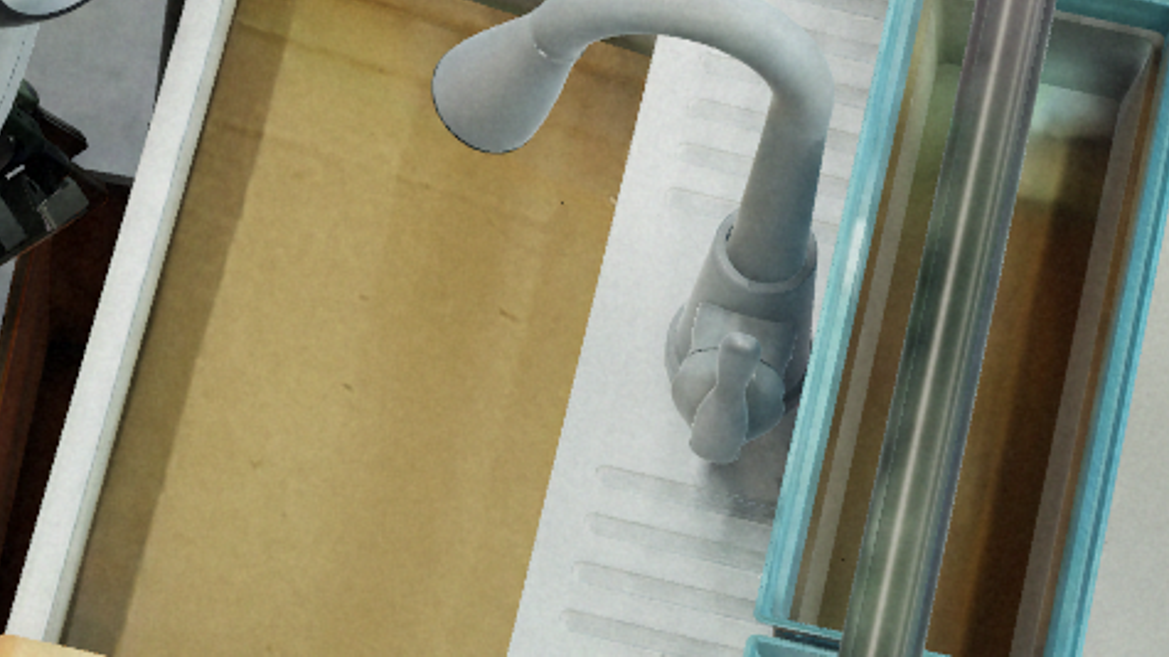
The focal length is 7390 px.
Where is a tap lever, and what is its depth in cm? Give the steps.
Location: (746, 387)
Endpoints: (684, 422), (775, 374)
Size in the image = √((775 − 684)² + (422 − 374)²) = 103 px
Actual size ≈ 3.3 cm
Distance = focal length × actual size ÷ size in the image = 7390 × 3.3 ÷ 103 = 236.8 cm
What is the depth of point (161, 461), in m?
2.505
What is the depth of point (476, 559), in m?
2.515
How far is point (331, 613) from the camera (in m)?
2.493
